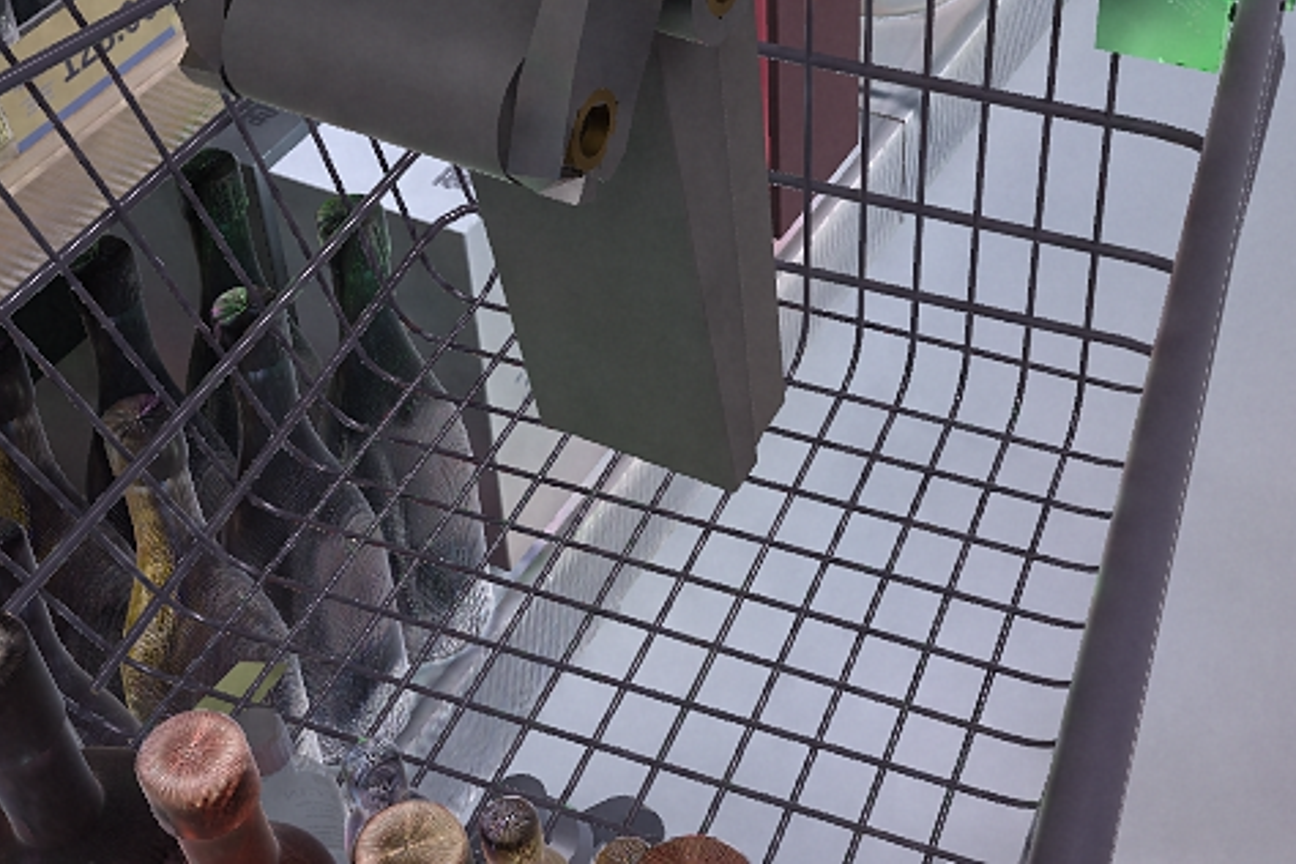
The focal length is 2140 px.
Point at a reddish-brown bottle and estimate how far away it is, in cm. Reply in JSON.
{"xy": [209, 764], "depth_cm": 52.2}
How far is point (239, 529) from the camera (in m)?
1.070
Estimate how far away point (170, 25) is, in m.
0.868
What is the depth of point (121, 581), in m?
1.063
